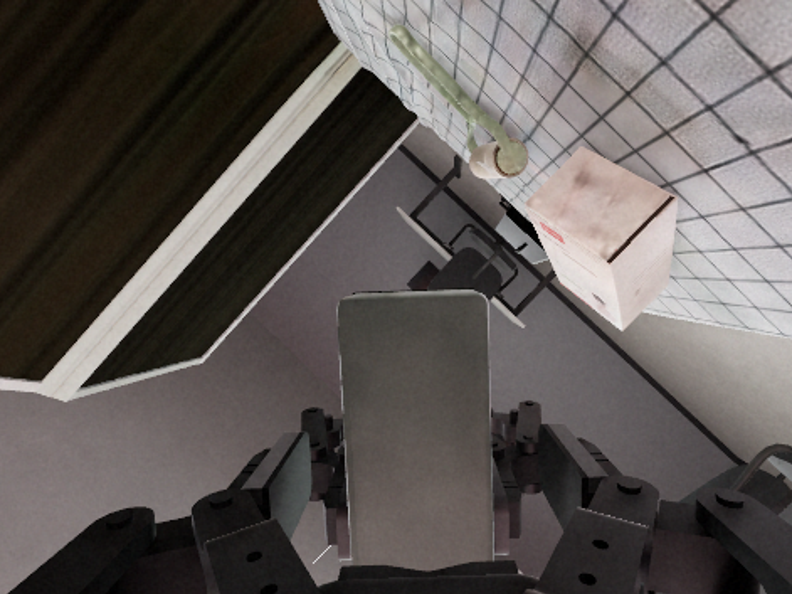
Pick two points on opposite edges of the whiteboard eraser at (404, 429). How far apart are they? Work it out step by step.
True span ~ 4.8 cm
Opposite edges: (343, 432), (490, 427)
Span in pixels = sqrt((490 - 343)**2 + (432 - 427)**2) = 147 px
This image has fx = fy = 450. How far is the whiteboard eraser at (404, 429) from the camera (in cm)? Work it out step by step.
Depth = focal length * true span / span in pixels = 450 * 4.8 / 147 = 14.7 cm
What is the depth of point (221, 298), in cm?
137.1
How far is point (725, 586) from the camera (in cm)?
8.9
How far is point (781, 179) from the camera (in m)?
0.26
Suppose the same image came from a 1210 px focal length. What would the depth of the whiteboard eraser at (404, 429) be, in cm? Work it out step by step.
Depth = focal length * true span / span in pixels = 1210 * 4.8 / 147 = 39.5 cm
